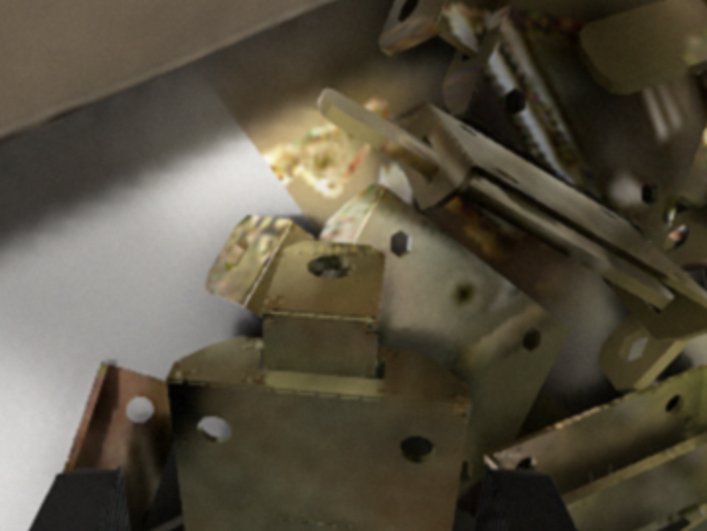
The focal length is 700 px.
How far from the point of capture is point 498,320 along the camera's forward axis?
127 mm

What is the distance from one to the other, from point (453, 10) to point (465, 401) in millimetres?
67

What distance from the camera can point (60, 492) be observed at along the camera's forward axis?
0.292 ft

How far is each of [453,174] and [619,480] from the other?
0.226ft

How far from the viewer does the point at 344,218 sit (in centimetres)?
11.6

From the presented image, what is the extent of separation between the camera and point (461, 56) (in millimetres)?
125

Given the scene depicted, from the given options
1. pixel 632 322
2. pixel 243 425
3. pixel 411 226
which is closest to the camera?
pixel 243 425

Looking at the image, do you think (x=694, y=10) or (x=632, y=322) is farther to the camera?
(x=632, y=322)

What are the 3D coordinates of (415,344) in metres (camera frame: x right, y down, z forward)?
(0.010, 0.013, 0.118)

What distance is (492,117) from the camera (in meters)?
0.118

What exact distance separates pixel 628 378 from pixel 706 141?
5.2 centimetres

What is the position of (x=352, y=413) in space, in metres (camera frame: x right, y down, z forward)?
(0.000, 0.019, 0.091)

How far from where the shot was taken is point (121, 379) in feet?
0.391

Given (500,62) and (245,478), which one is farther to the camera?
(500,62)

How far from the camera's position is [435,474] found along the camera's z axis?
0.094m

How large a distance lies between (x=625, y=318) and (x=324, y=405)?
84 millimetres

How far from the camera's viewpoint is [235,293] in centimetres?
11.1
